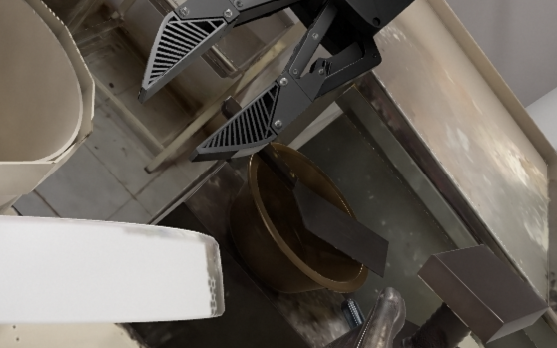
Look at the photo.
**Question:** The spot at pixel (455, 57) is less than 300 cm from camera, true?
(A) Yes (B) No
**Answer:** A

**Question:** Estimate how far from the lens the metal spatula at (310, 203) is.
(A) 158.8 cm (B) 35.0 cm (C) 74.5 cm
**Answer:** C

**Question:** So how far away from us is the spot at pixel (217, 48) in this picture?
(A) 182.9 cm (B) 391.3 cm (C) 1791.5 cm (D) 837.3 cm
**Answer:** A

**Question:** Farther one, the spot at pixel (413, 109) or the spot at pixel (309, 225)?
(A) the spot at pixel (309, 225) (B) the spot at pixel (413, 109)
**Answer:** B

